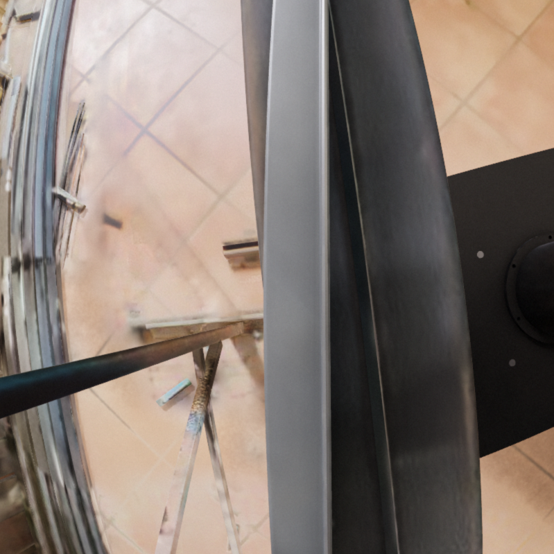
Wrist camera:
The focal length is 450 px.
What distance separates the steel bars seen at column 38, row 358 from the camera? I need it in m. From the viewpoint of this photo, the steel bars seen at column 38, row 358 is 1.160 meters away.
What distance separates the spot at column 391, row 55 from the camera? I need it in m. From the viewpoint of this photo, the spot at column 391, row 55 is 0.149 meters away.
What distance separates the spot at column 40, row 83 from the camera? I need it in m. From the viewpoint of this photo, the spot at column 40, row 83 is 1.224 meters away.
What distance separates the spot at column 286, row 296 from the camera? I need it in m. From the viewpoint of this photo, the spot at column 286, row 296 is 0.146 meters away.
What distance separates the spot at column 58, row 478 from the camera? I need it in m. From the viewpoint of this photo, the spot at column 58, row 478 is 1.134 meters away.
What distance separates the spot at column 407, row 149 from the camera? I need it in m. From the viewpoint of this photo, the spot at column 407, row 149 is 0.146 meters away.
